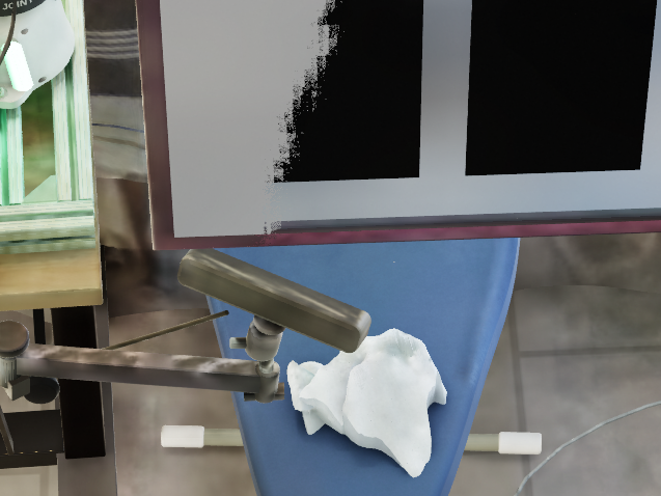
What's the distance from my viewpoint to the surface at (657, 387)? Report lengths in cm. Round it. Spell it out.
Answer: four hundred forty-seven centimetres
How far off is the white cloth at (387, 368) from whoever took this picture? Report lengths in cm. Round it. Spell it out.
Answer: three hundred twenty-eight centimetres
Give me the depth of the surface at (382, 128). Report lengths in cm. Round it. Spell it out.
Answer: two hundred sixty-eight centimetres
